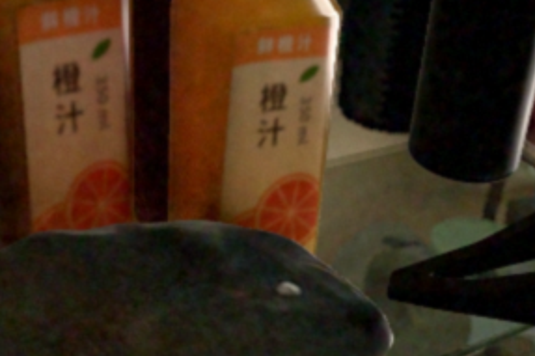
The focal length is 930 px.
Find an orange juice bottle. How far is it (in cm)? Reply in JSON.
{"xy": [235, 110], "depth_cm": 35.2}
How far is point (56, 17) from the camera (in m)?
0.34
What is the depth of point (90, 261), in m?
0.32
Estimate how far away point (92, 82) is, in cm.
36.1
